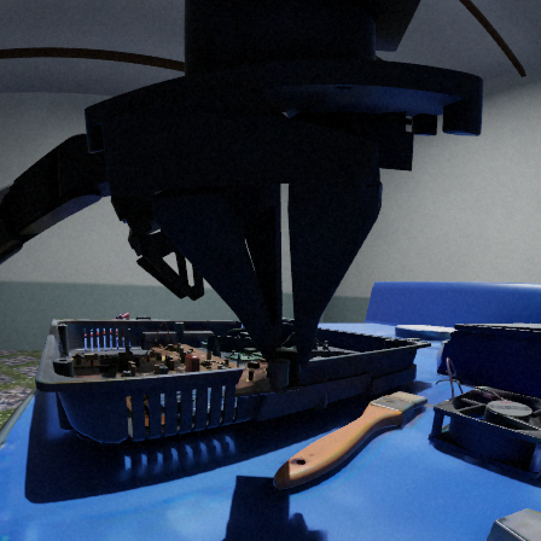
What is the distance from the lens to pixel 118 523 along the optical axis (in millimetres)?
81

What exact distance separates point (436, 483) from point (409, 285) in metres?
1.148

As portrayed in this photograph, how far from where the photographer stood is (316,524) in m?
0.090

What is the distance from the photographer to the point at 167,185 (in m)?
0.072

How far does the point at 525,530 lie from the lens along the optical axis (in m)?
0.048

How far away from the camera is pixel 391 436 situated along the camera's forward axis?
172mm

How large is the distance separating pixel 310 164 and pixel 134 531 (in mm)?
131

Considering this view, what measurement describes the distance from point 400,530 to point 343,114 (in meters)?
0.166

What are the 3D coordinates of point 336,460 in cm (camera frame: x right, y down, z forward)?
(3.2, 9.4, 13.3)

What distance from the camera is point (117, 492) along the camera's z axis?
0.101 meters

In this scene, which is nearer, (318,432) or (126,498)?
(126,498)

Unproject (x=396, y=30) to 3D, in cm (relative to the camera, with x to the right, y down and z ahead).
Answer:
(3.5, -7.5, 7.1)

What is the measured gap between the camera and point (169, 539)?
77 mm

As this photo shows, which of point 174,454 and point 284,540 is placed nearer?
point 284,540

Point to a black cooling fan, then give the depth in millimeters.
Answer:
[502, 442], 115 millimeters

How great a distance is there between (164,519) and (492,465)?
17.0 cm

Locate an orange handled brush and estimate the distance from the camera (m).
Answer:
(395, 409), 0.193 m

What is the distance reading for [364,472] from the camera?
0.424 feet

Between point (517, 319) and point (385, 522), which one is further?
point (517, 319)

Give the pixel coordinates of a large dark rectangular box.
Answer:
[490,354]

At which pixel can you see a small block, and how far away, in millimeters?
[508, 539], 49 millimeters
